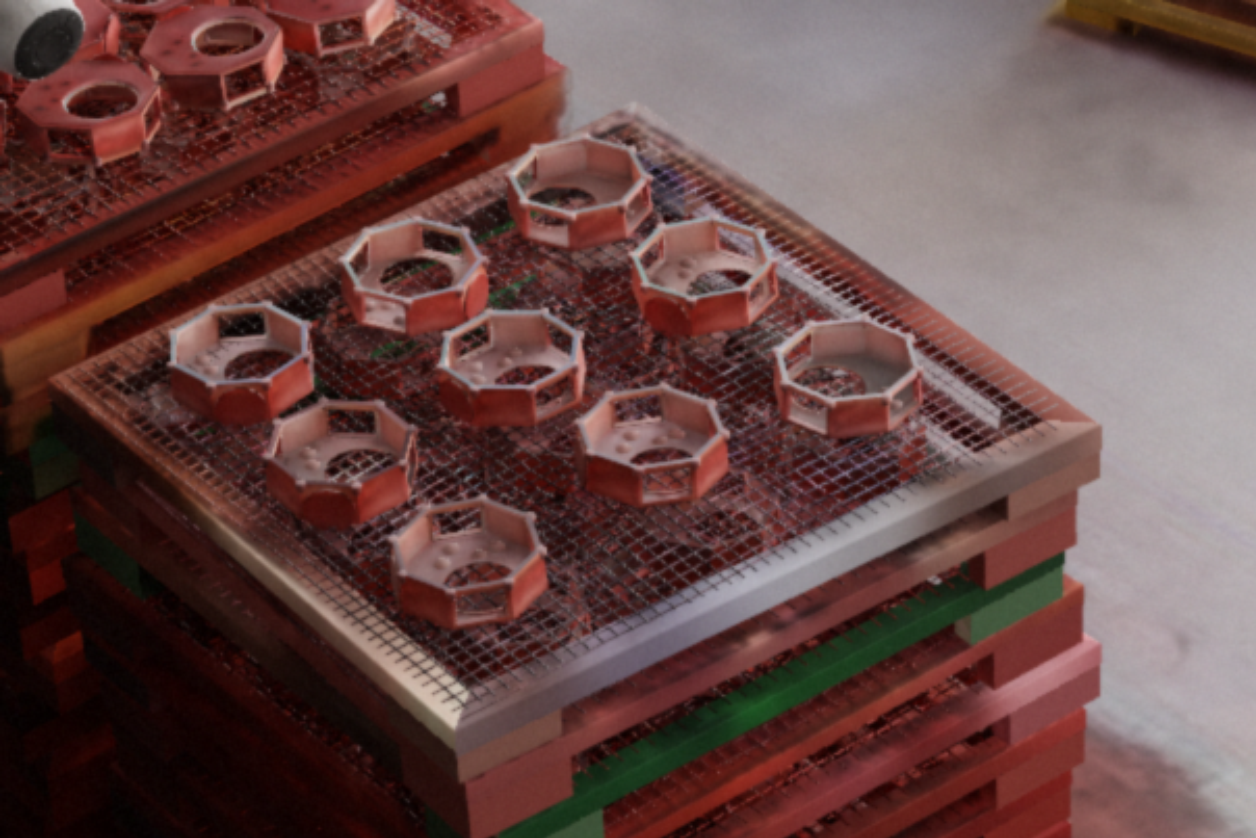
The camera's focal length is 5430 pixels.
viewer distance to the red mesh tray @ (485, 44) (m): 4.8
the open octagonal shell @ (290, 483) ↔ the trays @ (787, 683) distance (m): 0.4
